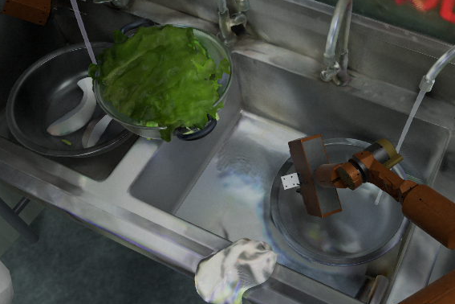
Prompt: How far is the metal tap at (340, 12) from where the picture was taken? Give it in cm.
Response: The distance from the camera to the metal tap at (340, 12) is 86.1 centimeters.

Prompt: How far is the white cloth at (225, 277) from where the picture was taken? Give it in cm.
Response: The distance from the camera to the white cloth at (225, 277) is 84.3 centimeters.

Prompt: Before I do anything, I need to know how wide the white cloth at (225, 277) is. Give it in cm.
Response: The real-world width of the white cloth at (225, 277) is close to 13.6 centimeters.

